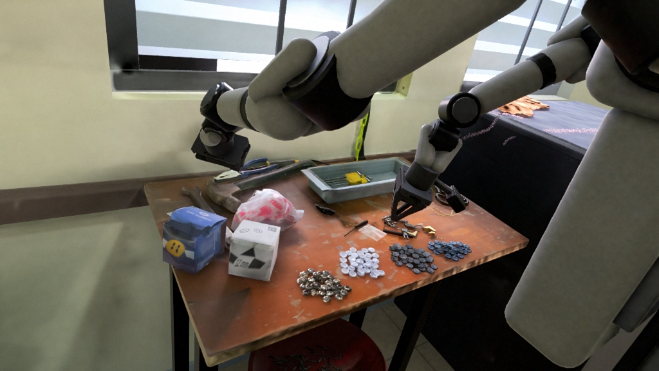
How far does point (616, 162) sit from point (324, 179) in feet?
2.328

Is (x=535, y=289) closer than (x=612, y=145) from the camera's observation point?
No

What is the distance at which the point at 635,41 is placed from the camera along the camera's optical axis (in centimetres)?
24.5

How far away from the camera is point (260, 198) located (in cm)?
76.3

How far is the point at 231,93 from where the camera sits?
54.7 centimetres

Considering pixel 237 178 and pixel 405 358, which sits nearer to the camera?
pixel 237 178

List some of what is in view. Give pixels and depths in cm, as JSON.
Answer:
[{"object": "white cardboard box", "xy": [243, 258], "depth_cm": 62.7}, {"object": "blue handled pliers", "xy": [232, 177], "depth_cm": 87.2}, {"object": "blue cardboard box", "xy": [184, 243], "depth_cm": 61.4}, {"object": "steel wrench", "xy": [194, 194], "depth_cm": 82.8}, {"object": "small clear zip bag", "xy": [375, 232], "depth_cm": 82.3}]

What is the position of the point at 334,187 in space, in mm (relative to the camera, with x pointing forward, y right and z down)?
(990, 13, 4)

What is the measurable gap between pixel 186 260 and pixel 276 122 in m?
0.328

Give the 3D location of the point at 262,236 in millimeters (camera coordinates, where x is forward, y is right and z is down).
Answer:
(633, -111, 85)

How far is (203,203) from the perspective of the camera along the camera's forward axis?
802 millimetres

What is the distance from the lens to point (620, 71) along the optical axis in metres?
0.327

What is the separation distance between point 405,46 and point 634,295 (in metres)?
0.329

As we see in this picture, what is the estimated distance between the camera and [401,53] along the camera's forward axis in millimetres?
329

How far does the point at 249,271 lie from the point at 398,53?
0.447 m

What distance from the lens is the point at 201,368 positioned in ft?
2.534

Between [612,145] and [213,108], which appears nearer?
[612,145]

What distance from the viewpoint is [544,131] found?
1.126 m
